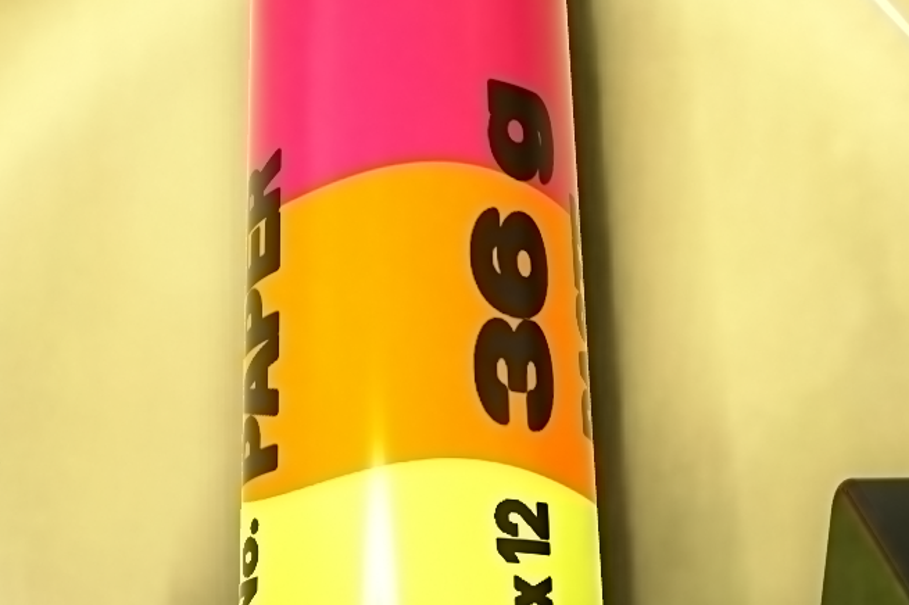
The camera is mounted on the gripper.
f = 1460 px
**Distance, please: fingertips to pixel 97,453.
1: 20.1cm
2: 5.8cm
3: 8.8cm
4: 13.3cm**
2

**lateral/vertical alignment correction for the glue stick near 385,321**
right 0.1cm, then up 0.8cm

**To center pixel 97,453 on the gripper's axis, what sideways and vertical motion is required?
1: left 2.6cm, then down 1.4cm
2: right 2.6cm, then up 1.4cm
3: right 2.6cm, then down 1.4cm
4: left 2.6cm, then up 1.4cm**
1

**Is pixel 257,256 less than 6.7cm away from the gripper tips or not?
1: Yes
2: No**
1

